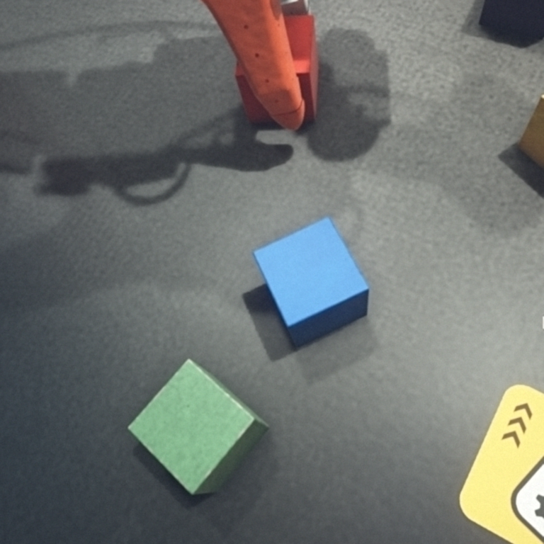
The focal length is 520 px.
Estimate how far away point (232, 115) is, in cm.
23.4
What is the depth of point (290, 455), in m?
0.177
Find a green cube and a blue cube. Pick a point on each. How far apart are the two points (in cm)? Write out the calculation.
Green cube: at (207, 445), depth ≈ 15.4 cm
Blue cube: at (334, 296), depth ≈ 16.5 cm
Gap in the image plane ≈ 5.9 cm
Depth gap = 16.5 − 15.4 = 1.1 cm
Distance = √(gap in the image plane² + depth gap²) = √(5.9² + 1.1²) = 6.0 cm
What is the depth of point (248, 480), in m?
0.177
